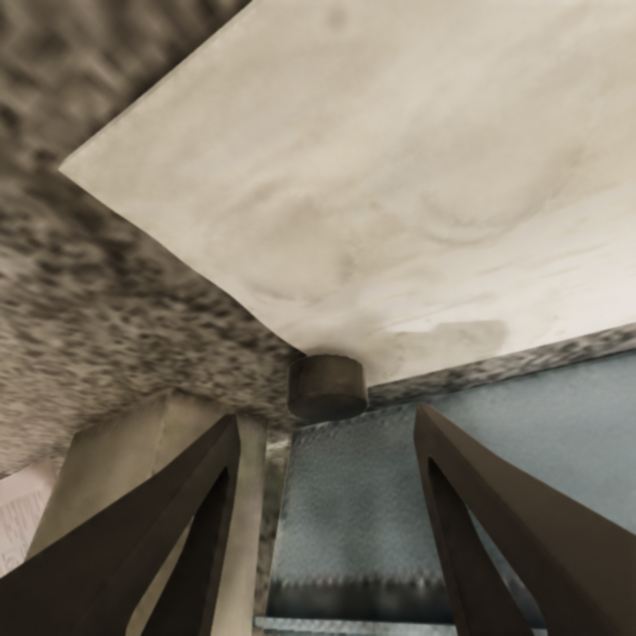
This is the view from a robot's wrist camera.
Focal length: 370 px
- i need the depth for the black vial cap at 329,382
(Unit: centimetres) Leave out the unit.
= 10.5
- i need the depth for the spot at 341,202
(Unit: centimetres) Leave out the unit.
= 6.5
- i need the depth for the spot at 397,288
(Unit: centimetres) Leave out the unit.
= 8.5
- i need the depth for the spot at 363,322
(Unit: centimetres) Leave out the unit.
= 9.7
- i need the depth for the spot at 48,380
(Unit: centimetres) Leave out the unit.
= 12.8
- i need the depth for the spot at 498,540
(Unit: centimetres) Leave out the unit.
= 6.1
- The spot at 20,341: less than 5 cm from camera?
= No
